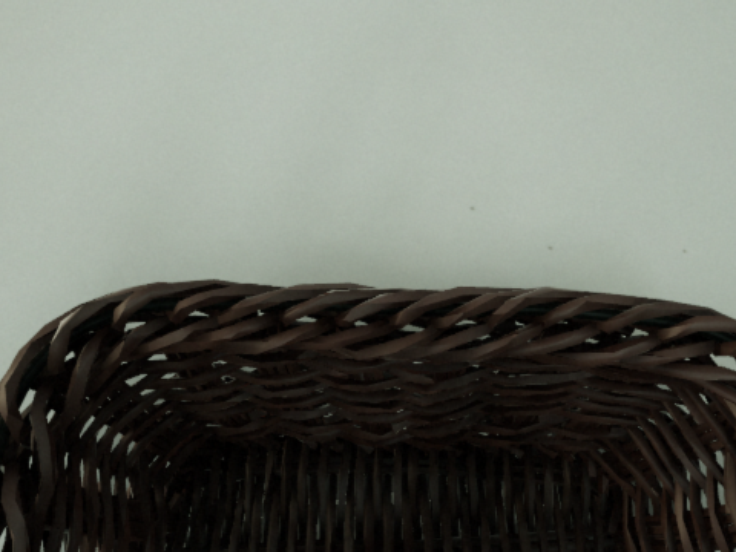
Depth-wise, the spot at (x=601, y=186) exceeds the dark brown woven basket at (x=351, y=414) by 2 inches.
The spot at (x=272, y=499) and the spot at (x=425, y=189) differ in depth, and the closer of them is the spot at (x=272, y=499).
The spot at (x=540, y=16) appears at a camera distance of 10 inches.
The distance of the spot at (x=105, y=126) from the dark brown woven basket at (x=351, y=414) is about 6 inches.
